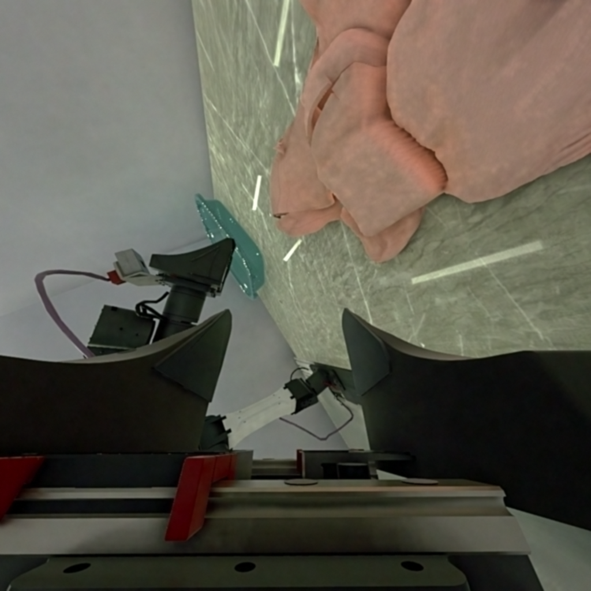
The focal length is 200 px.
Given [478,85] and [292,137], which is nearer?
[478,85]

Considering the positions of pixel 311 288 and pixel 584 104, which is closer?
pixel 584 104

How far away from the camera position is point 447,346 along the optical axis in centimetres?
23.8

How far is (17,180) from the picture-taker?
1.283 ft

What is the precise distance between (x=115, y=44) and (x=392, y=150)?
0.490 m

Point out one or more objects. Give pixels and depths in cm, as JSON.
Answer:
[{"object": "teal container", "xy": [213, 216], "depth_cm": 56.8}]

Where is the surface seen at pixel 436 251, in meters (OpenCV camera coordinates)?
(0.141, -0.044, 0.196)

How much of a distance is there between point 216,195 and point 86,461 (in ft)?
2.657

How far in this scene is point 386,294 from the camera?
0.277m

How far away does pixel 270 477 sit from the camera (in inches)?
3.42

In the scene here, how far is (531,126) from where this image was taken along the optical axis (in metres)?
0.097

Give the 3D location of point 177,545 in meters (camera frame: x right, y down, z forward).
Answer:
(-0.016, 0.033, 0.026)

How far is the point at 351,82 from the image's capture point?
0.128m

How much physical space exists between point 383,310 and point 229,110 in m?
0.463

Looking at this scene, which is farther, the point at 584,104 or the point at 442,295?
the point at 442,295

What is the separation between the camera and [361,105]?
0.447 ft

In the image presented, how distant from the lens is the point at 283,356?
93.2cm

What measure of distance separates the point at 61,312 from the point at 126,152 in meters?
0.687
